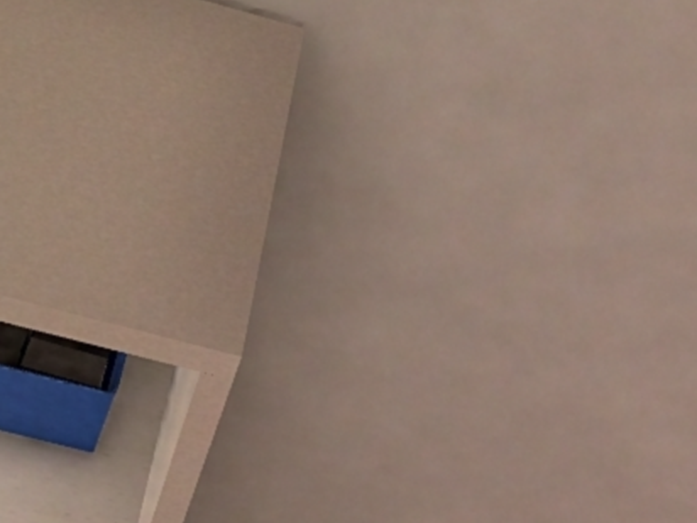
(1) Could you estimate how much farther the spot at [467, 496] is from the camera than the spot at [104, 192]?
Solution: About 17.0 inches
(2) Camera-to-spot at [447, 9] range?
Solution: About 35.6 inches
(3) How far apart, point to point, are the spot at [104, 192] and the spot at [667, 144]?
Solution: About 13.9 inches
